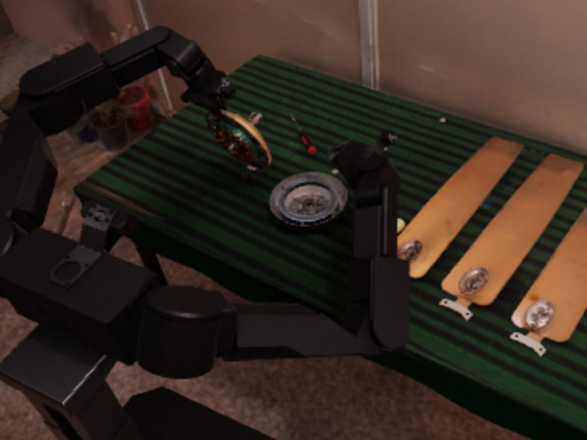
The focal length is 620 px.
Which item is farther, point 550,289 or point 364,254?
point 550,289

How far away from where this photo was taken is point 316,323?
1066 mm

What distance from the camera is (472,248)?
4.775 ft

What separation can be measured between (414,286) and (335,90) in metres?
0.831

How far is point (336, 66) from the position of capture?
2.162m

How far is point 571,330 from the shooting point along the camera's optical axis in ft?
4.075

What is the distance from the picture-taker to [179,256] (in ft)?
5.510

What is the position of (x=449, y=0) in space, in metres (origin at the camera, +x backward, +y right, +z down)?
(-1.689, 0.433, -0.611)

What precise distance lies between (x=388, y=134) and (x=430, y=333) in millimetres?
434

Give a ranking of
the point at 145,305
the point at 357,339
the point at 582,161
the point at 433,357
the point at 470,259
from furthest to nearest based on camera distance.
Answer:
the point at 582,161, the point at 470,259, the point at 433,357, the point at 357,339, the point at 145,305

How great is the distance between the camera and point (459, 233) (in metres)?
1.497

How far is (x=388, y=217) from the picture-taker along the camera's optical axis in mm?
1177

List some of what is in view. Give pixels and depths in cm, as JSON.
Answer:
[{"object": "round motor component", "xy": [256, 154], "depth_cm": 154.6}, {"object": "tan fan blade", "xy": [578, 267], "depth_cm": 137.4}]

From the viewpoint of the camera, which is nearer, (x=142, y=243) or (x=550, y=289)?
(x=550, y=289)

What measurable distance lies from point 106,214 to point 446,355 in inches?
28.02

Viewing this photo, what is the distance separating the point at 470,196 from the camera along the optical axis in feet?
5.155

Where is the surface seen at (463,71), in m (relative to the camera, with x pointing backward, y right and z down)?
(-1.800, 0.504, -0.441)

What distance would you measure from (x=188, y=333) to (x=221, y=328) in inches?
2.36
